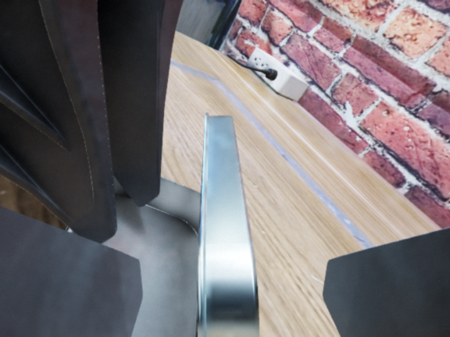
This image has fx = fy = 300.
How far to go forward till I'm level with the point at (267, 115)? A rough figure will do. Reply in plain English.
38 cm ahead.
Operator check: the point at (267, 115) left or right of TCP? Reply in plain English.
From what I can see, right.
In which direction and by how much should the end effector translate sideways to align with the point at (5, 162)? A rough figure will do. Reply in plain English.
Maybe 7 cm left.
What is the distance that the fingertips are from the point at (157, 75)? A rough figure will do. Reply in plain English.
The fingertips are 7 cm from the point at (157, 75).
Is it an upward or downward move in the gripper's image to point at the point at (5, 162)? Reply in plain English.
Go up to aim at the point at (5, 162).
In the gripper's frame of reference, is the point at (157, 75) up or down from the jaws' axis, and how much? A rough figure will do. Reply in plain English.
The TCP, moving up or down in gripper coordinates to center on the point at (157, 75), needs to go 5 cm up.
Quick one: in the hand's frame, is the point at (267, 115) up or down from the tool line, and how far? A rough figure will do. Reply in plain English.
The up/down move of the end effector in its own frame that lines it up with the point at (267, 115) is 2 cm down.
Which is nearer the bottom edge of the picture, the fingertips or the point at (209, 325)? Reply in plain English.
The point at (209, 325) is nearer the bottom of the picture than the fingertips.
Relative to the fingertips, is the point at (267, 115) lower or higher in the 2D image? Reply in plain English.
The point at (267, 115) is higher in the 2D image.
